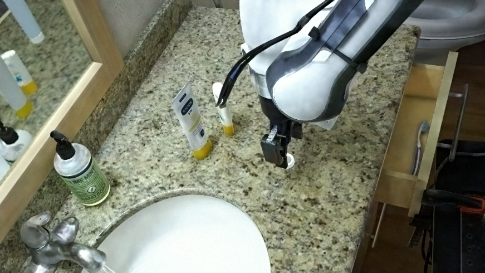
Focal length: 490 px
Question: The green soap bottle @ <91, 193> — how wide is it in reality? (in cm) Leave out the unit.
Answer: 6.5

